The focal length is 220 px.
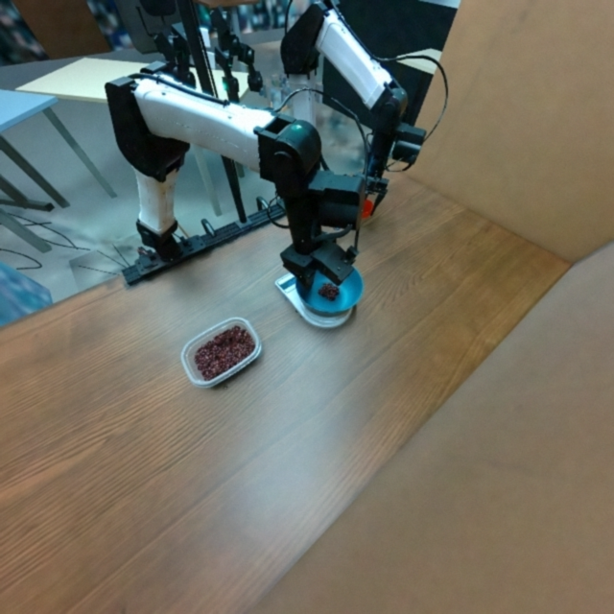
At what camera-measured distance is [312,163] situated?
30.0 centimetres

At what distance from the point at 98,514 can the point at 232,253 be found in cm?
65.1

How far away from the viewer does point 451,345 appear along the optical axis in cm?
58.2

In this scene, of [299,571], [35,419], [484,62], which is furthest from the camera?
[484,62]

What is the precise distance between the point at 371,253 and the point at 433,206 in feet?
1.247

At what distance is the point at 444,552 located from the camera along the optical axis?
196 mm

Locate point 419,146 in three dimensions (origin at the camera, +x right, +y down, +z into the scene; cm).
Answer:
(27.7, -39.5, 54.3)

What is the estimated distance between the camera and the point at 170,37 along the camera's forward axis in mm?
1005

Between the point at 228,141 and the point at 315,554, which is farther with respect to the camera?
the point at 315,554

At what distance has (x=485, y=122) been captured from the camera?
27.48 inches

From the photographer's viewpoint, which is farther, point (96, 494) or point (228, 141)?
point (96, 494)

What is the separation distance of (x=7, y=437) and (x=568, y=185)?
153.3 centimetres

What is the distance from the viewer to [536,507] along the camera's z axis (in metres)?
0.171

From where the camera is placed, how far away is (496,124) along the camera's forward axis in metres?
0.683

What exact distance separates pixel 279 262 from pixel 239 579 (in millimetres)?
687

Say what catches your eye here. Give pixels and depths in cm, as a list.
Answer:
- clear plastic container (202, 338): 50.5 cm
- dark red beans (221, 341): 51.9 cm

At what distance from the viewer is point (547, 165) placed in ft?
2.153

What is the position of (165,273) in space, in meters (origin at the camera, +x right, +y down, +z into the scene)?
(-0.431, -0.101, 0.673)
